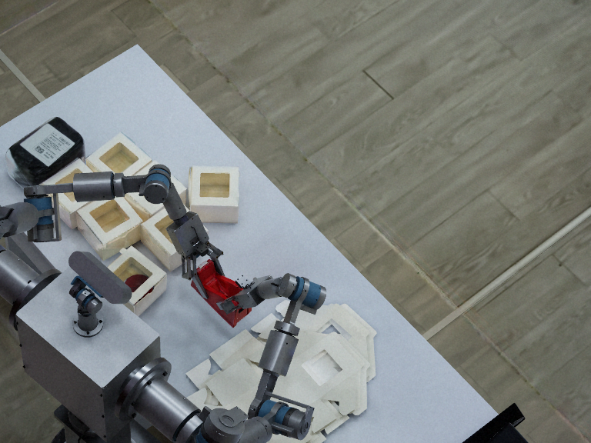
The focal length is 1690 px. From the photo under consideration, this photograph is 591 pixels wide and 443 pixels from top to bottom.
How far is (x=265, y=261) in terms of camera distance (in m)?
4.62

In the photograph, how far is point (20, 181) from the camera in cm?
465.5

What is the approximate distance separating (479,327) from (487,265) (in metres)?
0.24

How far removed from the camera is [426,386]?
4440 mm

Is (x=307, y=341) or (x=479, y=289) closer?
(x=307, y=341)

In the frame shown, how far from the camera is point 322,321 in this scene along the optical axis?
451.1 centimetres

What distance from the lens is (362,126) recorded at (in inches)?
233.66

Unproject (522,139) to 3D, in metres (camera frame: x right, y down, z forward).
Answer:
(0.800, -0.288, 5.945)

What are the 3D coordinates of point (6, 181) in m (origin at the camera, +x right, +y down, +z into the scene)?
(-0.805, -0.110, 4.706)

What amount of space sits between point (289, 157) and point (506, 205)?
2.508 ft

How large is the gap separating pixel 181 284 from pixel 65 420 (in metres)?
0.63

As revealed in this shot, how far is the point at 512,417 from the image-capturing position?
424.6 centimetres

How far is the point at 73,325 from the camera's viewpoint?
3709 millimetres

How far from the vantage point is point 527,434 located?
5328mm

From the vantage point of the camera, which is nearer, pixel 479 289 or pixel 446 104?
pixel 479 289

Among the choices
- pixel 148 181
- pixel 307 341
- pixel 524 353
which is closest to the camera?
pixel 148 181

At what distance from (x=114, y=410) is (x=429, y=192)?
226.1 cm
